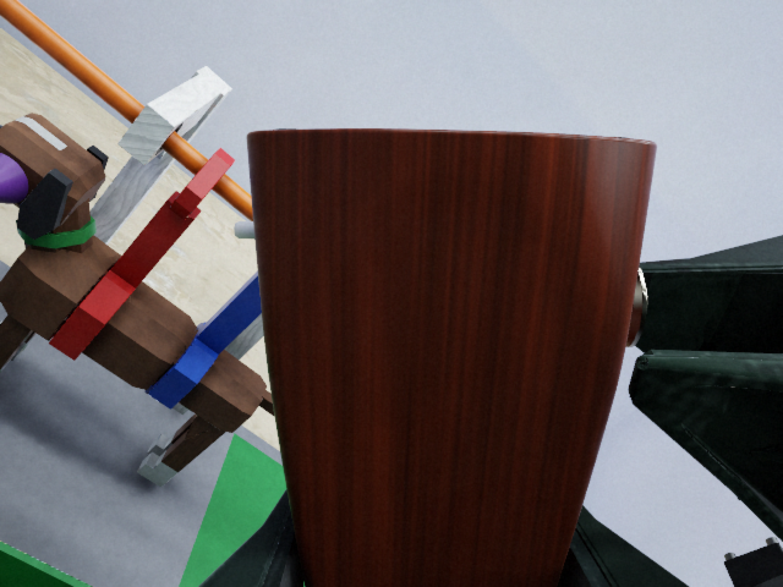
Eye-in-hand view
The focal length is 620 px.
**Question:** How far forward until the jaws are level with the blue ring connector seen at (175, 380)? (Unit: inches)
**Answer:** 5.1

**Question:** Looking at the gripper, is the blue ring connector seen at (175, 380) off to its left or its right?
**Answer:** left

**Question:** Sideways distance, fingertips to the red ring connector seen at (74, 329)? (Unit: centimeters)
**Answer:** left by 16.6

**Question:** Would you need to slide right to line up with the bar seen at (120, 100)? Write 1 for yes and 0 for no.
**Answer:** 0

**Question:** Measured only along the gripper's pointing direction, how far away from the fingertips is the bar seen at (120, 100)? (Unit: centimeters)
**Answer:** 9.6

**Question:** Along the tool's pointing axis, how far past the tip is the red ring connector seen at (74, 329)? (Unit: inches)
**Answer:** 4.6

